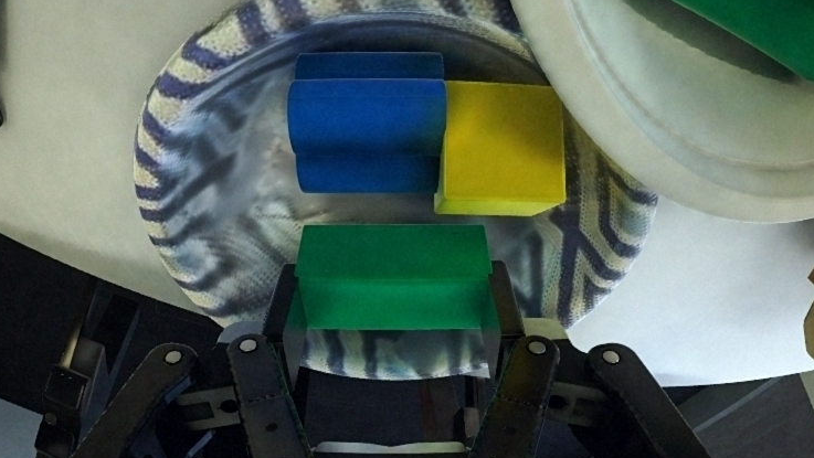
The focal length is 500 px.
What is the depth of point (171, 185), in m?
0.127
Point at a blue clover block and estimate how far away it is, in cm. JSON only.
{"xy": [358, 135], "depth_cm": 11.6}
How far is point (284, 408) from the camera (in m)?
0.094
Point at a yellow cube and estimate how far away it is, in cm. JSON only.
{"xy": [505, 178], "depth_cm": 11.5}
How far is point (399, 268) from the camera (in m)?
0.149
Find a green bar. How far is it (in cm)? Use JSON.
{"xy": [415, 289], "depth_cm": 14.8}
